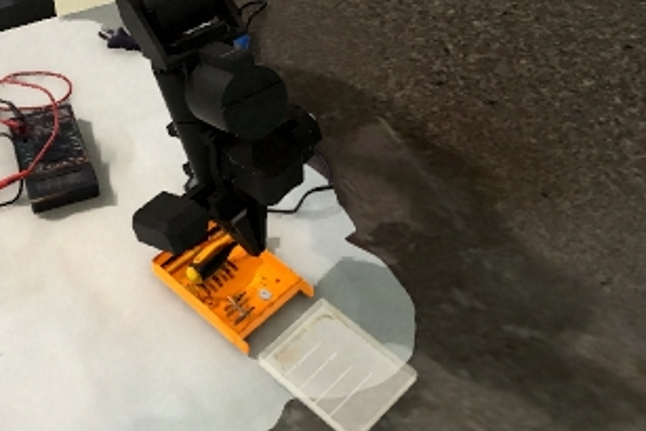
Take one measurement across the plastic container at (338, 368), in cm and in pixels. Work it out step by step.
Physical span ≈ 11.4 cm
Edge pixels: (290, 327), (387, 410)
Apparent span = sqrt((387 - 290)^2 + (410 - 327)^2) = 128 px
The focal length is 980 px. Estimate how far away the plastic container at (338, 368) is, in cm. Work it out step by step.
Distance from the camera = focal length * physical span / apparent span = 980 * 11.4 / 128 = 87.3 cm
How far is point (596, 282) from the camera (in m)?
0.924
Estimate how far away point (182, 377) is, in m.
0.858
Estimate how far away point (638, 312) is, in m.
0.900
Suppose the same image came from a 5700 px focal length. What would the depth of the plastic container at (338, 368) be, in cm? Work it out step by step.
Distance from the camera = focal length * physical span / apparent span = 5700 * 11.4 / 128 = 507.7 cm
